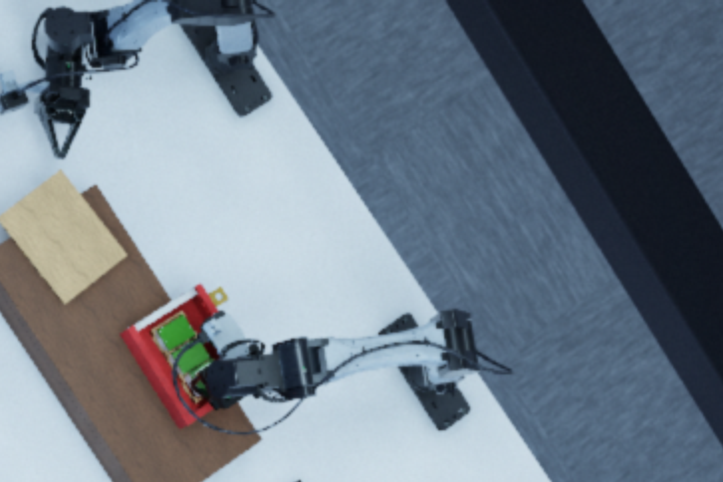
I'm wondering how far the case located at (96, 383) is from the board located at (42, 220). Tell me briefly.
The distance is about 0.27m.
Edge to edge, how wide is the board? Tell me briefly.
Roughly 0.17m.
How much distance separates the camera from the case? Tell me briefly.
That's 3.37m.
